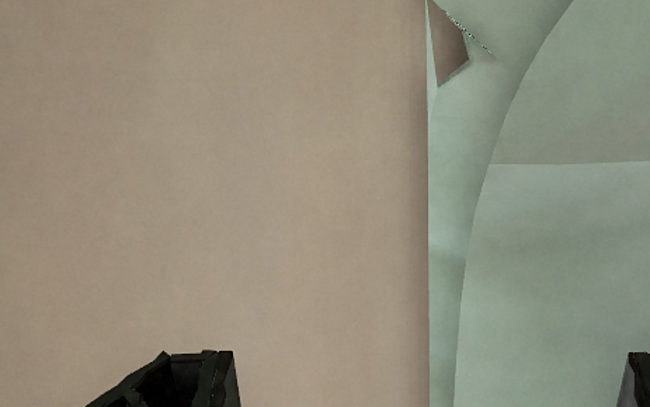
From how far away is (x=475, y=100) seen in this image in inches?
5.82

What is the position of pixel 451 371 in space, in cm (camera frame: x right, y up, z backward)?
(1.7, -2.3, -15.3)

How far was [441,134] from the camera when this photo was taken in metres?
0.150

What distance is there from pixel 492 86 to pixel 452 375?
40mm

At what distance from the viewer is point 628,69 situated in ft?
0.382

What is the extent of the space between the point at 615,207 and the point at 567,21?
21mm

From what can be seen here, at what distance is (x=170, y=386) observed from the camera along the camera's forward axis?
3.80 inches

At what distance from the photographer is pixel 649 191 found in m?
0.119

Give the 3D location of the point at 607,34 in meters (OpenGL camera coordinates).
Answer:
(0.030, 0.018, -0.116)

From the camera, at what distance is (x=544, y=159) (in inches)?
4.62

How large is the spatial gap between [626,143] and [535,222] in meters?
0.013

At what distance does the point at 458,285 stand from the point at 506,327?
2.8 centimetres

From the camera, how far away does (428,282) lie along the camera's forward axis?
0.153 meters

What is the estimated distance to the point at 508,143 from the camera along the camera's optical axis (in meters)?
0.117

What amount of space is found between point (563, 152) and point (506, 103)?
0.102ft

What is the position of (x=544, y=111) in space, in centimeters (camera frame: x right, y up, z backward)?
(2.3, 1.0, -11.7)

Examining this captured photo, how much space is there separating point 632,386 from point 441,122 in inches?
2.53

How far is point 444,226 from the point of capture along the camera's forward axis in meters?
0.151
